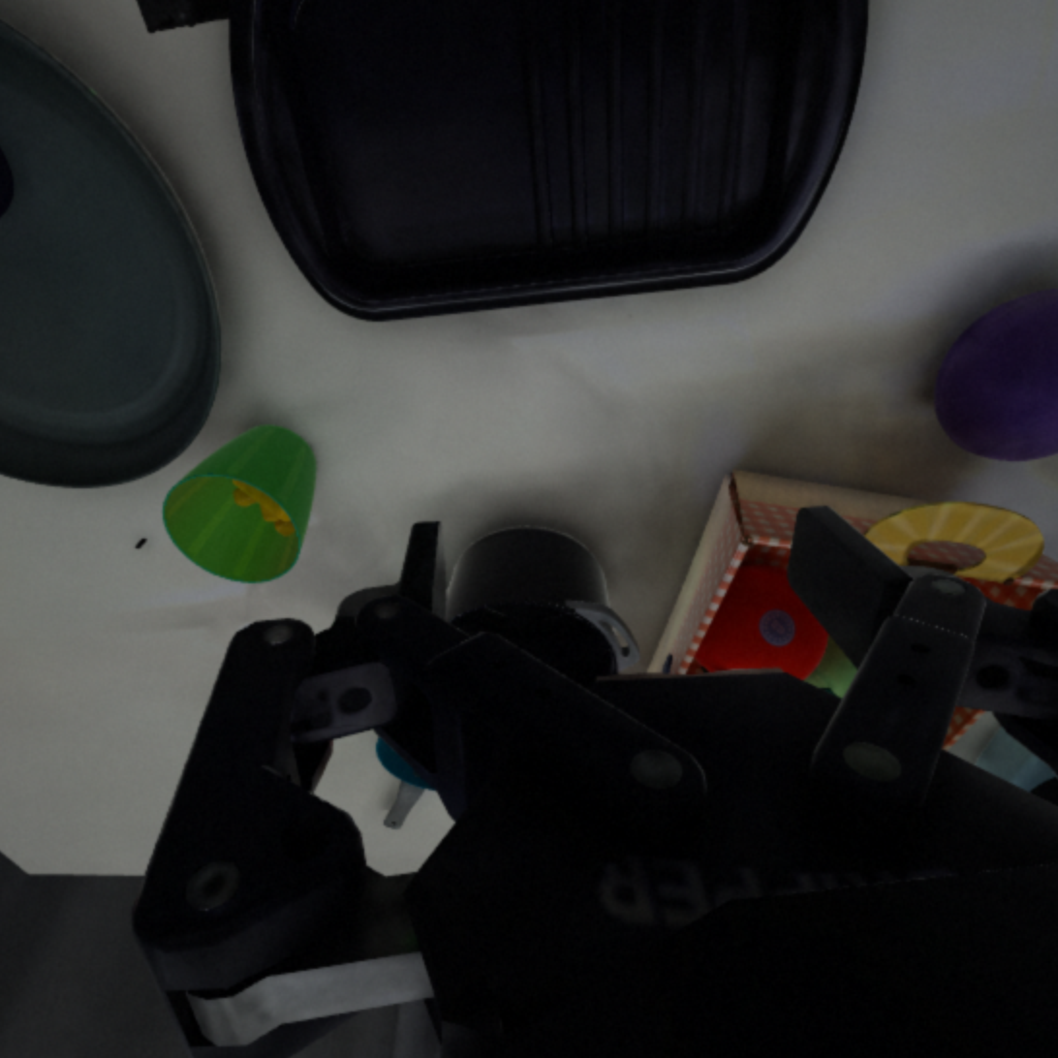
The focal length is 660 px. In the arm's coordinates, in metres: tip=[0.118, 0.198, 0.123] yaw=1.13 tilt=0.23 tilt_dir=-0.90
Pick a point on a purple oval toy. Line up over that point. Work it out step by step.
Purple oval toy: at (1002, 405)
Where the gripper would land: (586, 289)
Offset right in the picture ≈ 0.196 m
Offset up in the picture ≈ -0.045 m
Picture right, in the arm's axes = (cos(yaw), sin(yaw)) = (cos(1.13), sin(1.13)) = (0.427, 0.904)
Picture up, in the arm's axes = (-sin(yaw), cos(yaw)) = (-0.904, 0.427)
Move = offset right · picture right + offset up · picture up = 0.196 · (0.427, 0.904) + (-0.045) · (-0.904, 0.427) = (0.124, 0.158) m
Goal = tip + move = (0.118, 0.198) + (0.124, 0.158) = (0.242, 0.356) m
Distance to move = √(0.124² + 0.158²) = 0.201 m
Lined up to begin with (within 0.02 m)? 0.201 ≥ 0.02, so no
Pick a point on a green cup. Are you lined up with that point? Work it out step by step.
Green cup: at (291, 469)
Where the gripper would land: (586, 289)
Offset right in the picture ≈ -0.163 m
Offset up in the picture ≈ -0.097 m
Picture right, in the arm's axes = (cos(yaw), sin(yaw)) = (cos(1.13), sin(1.13)) = (0.427, 0.904)
Picture up, in the arm's axes = (-sin(yaw), cos(yaw)) = (-0.904, 0.427)
Move = offset right · picture right + offset up · picture up = -0.163 · (0.427, 0.904) + (-0.097) · (-0.904, 0.427) = (0.018, -0.189) m
Goal = tip + move = (0.118, 0.198) + (0.018, -0.189) = (0.136, 0.009) m
Distance to move = √(0.018² + (-0.189)²) = 0.190 m
Lined up (within 0.02 m)? 0.190 ≥ 0.02, so no
